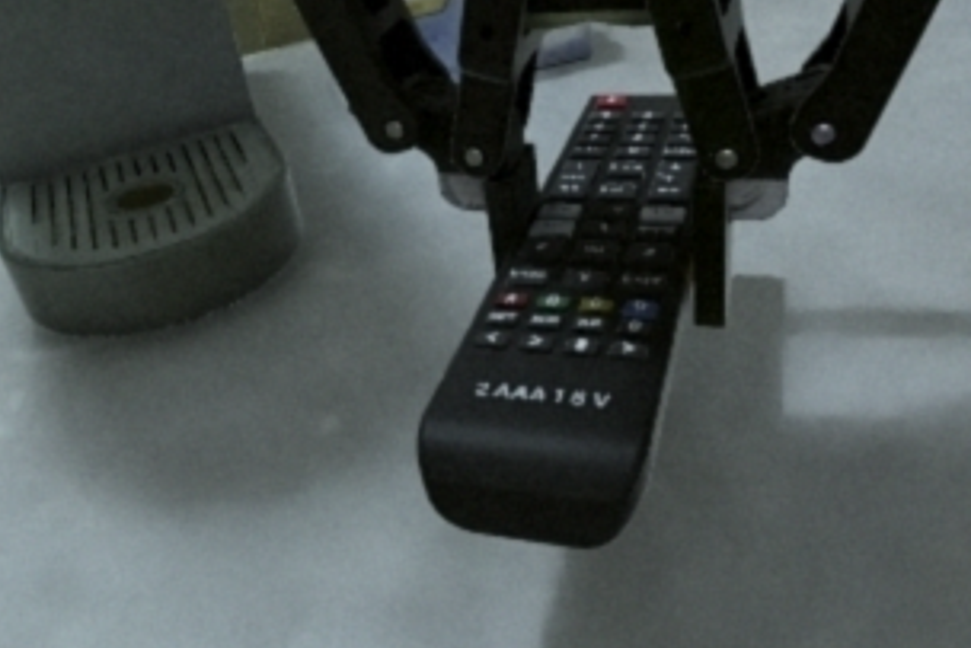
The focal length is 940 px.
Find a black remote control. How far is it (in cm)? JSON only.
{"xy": [576, 454], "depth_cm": 15.7}
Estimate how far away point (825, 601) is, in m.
0.200
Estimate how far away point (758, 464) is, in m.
0.235
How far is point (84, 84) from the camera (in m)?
0.367
